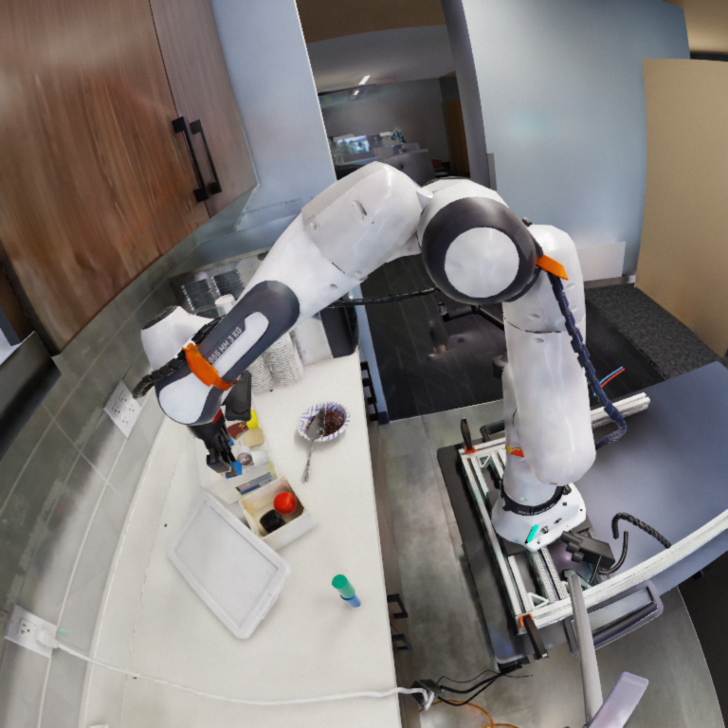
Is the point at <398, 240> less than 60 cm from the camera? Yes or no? yes
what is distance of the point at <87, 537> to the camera 58 cm
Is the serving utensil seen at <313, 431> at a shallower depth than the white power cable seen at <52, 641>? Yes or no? no
